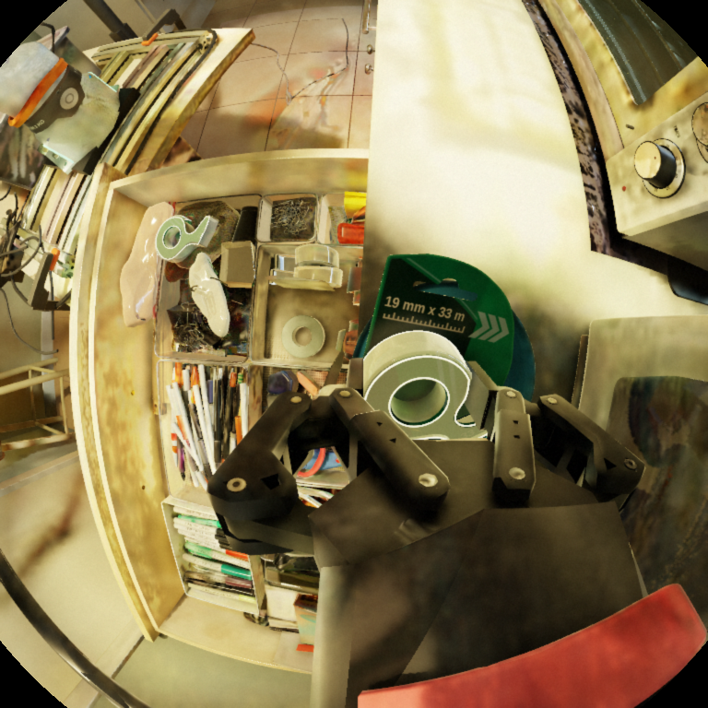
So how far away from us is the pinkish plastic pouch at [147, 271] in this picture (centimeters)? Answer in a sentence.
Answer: The pinkish plastic pouch at [147, 271] appears at a camera distance of 36.1cm.
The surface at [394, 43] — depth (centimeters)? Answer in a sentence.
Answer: Measured from the camera, the surface at [394, 43] is 20.1cm away.
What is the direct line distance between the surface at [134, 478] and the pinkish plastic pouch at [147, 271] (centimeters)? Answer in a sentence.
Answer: The real-world distance between the surface at [134, 478] and the pinkish plastic pouch at [147, 271] is approximately 31.5cm.
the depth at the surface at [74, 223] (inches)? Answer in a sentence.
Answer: The range from the camera to the surface at [74, 223] is 13.4in.
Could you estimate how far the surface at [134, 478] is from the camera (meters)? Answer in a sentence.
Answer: The surface at [134, 478] sits 0.379m from the camera.
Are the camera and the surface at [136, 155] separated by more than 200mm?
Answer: yep
